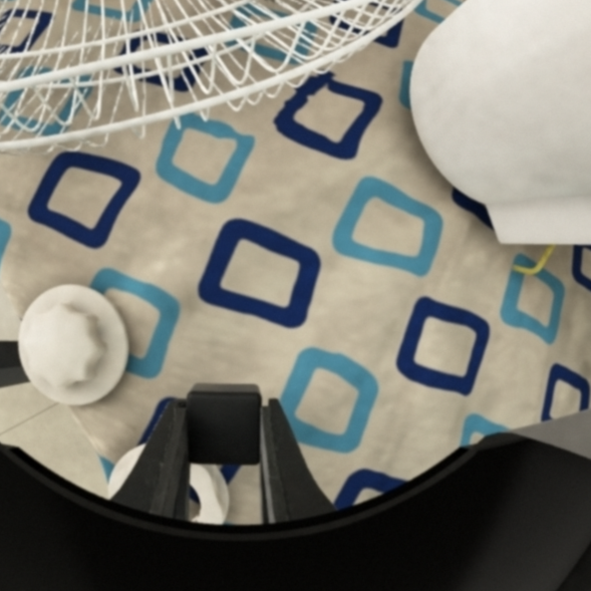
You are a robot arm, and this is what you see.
Give an estimate of the distance between the white blade cap at pixel (55, 340) and the small black box at pixel (212, 418). Report lengths in inches. Answer in a sentence. -> The direct distance between the white blade cap at pixel (55, 340) and the small black box at pixel (212, 418) works out to 3.6 inches.
Can you see whether the fan stand at pixel (532, 92) or the white blade cap at pixel (55, 340) is farther from the camera? Answer in a sentence. -> Seen from the camera, of the fan stand at pixel (532, 92) and the white blade cap at pixel (55, 340) the further one is the white blade cap.
From this vantage point, how far off is the point at (522, 307) (inches)? Answer in a sentence. -> From the viewpoint of this photo, the point at (522, 307) is 8.2 inches away.
In the actual world, the fan stand at pixel (532, 92) is how far from the point at (472, 117) (inches)? Answer in a sentence. -> From the fan stand at pixel (532, 92) to the point at (472, 117) it is 1.4 inches.
Please report the distance between the lens and the small black box at pixel (212, 418). Report lengths in inches. Answer in a sentence. -> Seen from the camera, the small black box at pixel (212, 418) lies at a depth of 4.2 inches.
distance from camera to the point at (23, 212) (inches)? Answer in a sentence. -> The distance from the camera to the point at (23, 212) comes out to 6.8 inches.
